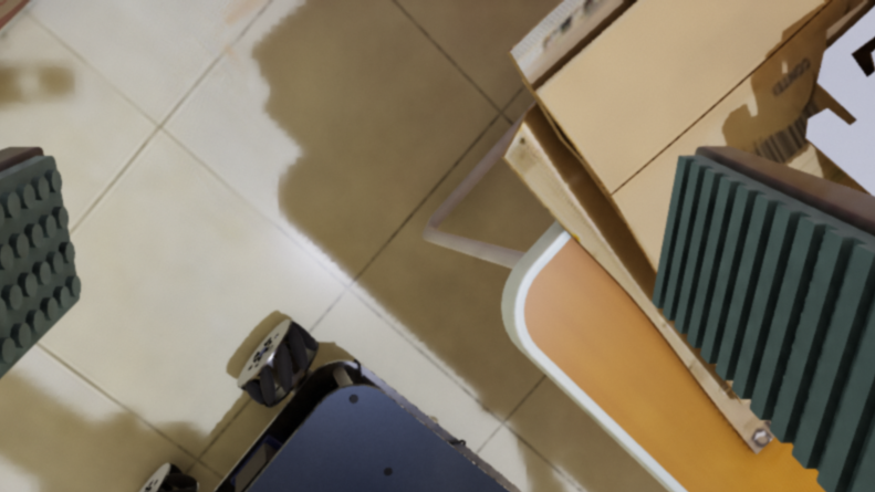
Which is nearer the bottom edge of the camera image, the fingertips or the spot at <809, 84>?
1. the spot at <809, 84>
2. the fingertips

2. the fingertips

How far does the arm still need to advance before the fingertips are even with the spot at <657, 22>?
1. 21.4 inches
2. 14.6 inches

2. 14.6 inches

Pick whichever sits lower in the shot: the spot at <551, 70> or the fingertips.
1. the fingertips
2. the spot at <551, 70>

1. the fingertips

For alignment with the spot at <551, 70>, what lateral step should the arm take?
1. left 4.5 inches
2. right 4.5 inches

2. right 4.5 inches

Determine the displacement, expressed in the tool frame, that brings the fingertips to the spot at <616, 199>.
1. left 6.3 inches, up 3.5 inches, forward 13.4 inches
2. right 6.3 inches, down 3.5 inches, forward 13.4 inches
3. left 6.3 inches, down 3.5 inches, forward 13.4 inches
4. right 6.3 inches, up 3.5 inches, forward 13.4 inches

2. right 6.3 inches, down 3.5 inches, forward 13.4 inches

